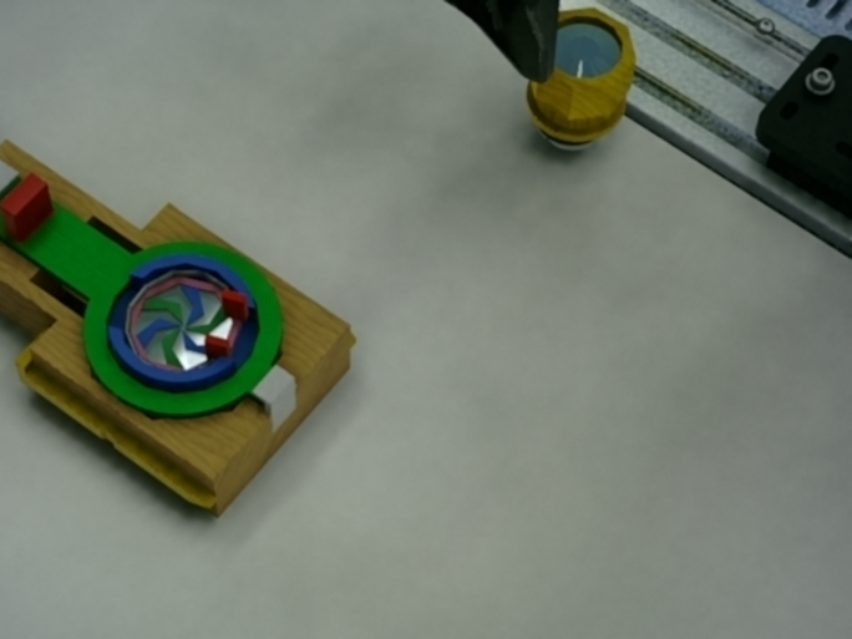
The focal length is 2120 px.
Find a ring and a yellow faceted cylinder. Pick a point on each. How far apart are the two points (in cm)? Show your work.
Ring: at (214, 373), depth ≈ 87.1 cm
Yellow faceted cylinder: at (576, 96), depth ≈ 93.3 cm
Difference in the image plane ≈ 19.7 cm
Depth difference = 93.3 - 87.1 = 6.2 cm
Straight-line distance = √(difference in the image plane² + depth difference²) = √(19.7² + 6.2²) = 20.7 cm
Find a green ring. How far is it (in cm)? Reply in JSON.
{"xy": [101, 265], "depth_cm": 90.4}
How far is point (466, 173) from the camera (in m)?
0.981
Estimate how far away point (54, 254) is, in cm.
90.6
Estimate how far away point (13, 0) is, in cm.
102.7
